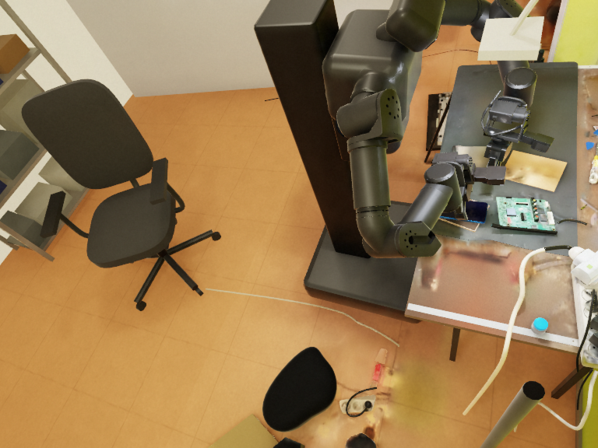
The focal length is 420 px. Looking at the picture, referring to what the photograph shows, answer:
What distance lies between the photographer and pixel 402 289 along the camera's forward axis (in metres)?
1.846

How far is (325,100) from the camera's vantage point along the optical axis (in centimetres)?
120.8

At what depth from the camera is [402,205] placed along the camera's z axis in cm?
208.5

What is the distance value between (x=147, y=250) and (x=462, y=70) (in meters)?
1.614

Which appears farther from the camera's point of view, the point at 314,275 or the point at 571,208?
the point at 314,275

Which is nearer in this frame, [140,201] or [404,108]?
[404,108]

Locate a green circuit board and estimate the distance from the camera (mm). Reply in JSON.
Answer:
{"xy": [525, 218], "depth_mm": 1285}

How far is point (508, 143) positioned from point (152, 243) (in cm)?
156.6

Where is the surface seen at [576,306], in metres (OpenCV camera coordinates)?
(0.725, 0.215, 1.125)

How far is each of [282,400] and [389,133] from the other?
4.231 feet

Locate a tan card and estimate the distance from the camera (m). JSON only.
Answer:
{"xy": [531, 170], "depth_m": 1.392}

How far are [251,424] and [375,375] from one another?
59.9cm

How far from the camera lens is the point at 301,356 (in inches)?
72.88

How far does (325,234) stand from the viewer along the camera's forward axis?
210.4 centimetres

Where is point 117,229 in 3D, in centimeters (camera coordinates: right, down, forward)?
(-94.5, 2.7, 212.2)

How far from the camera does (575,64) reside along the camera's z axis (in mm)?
1596

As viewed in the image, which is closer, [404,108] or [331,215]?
[404,108]

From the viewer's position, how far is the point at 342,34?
3.543ft

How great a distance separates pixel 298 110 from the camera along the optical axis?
1.280 m
